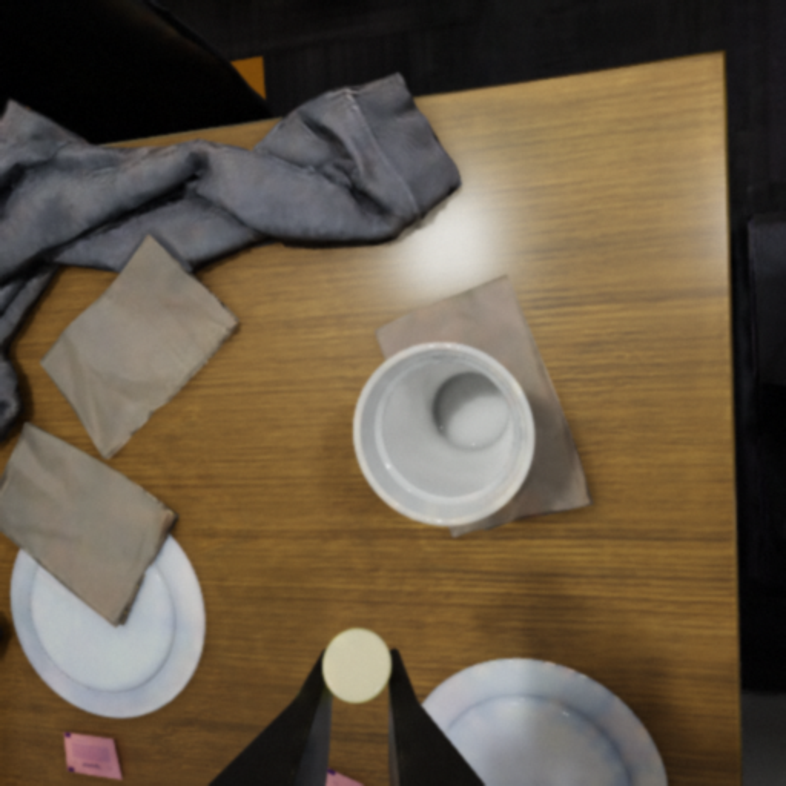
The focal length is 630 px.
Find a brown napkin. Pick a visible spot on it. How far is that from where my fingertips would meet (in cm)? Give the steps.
Where the fingertips would meet: pixel (363, 667), depth ~ 18.9 cm
Brown napkin: pixel (163, 309), depth ~ 49.7 cm
Forward = object depth - fingertip depth = 49.7 - 18.9 = 30.8 cm
Right of the fingertips ~ -17.3 cm
Down from the fingertips ~ -14.9 cm
Straight-line distance = sqrt(forward**2 + right**2 + down**2) = sqrt(30.8**2 + (-17.3)**2 + (-14.9)**2) = 38.3 cm
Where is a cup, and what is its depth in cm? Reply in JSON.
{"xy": [442, 441], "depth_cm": 43.1}
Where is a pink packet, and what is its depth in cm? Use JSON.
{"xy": [79, 751], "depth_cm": 54.6}
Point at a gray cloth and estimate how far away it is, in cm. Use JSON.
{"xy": [183, 191], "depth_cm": 48.2}
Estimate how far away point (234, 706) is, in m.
0.51
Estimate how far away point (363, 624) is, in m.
0.48
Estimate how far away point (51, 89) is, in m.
0.68
